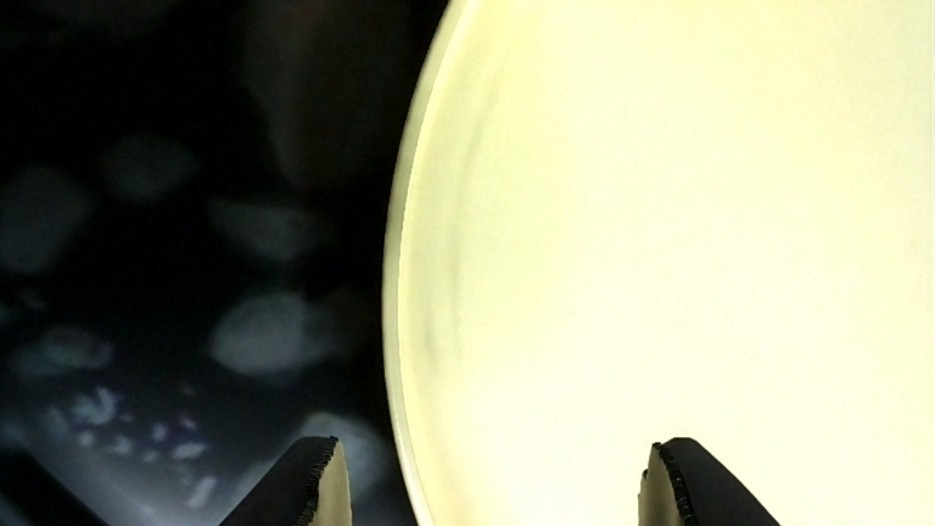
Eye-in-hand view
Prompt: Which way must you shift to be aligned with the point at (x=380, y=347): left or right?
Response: Left

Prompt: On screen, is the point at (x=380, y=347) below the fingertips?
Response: No

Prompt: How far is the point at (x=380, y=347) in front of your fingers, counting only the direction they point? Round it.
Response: 0.06 m

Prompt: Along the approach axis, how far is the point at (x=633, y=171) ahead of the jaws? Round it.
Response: 0.08 m

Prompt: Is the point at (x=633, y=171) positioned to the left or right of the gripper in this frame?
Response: Right

